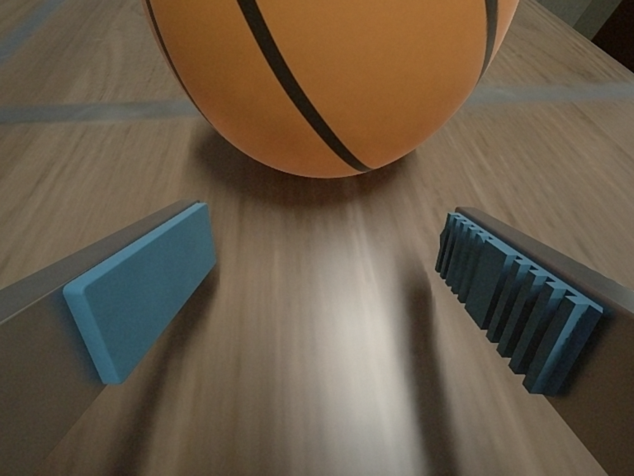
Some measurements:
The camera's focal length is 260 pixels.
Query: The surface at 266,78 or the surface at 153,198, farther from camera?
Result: the surface at 153,198
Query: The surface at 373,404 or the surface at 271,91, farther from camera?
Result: the surface at 373,404
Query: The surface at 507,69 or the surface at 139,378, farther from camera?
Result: the surface at 507,69
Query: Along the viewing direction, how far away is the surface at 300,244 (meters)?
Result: 0.114 m
